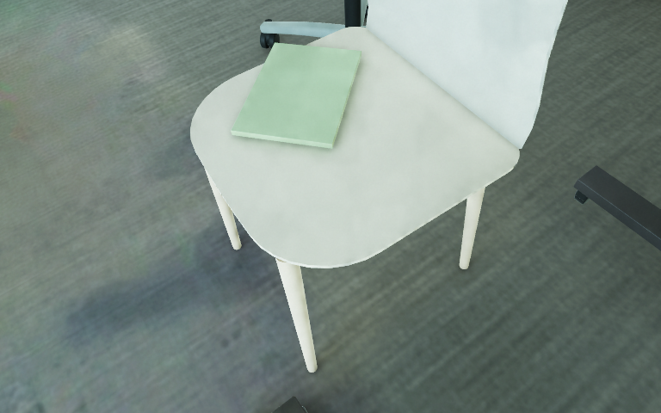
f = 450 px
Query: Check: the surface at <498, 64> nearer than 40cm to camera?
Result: No
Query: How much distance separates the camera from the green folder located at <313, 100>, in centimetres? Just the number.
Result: 76.6
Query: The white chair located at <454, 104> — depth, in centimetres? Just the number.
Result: 76.0
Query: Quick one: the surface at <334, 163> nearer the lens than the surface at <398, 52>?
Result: Yes
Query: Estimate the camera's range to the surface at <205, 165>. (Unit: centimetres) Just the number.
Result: 71.2
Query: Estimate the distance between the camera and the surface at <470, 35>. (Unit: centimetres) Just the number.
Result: 69.2
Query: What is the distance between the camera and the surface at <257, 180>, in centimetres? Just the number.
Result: 68.9
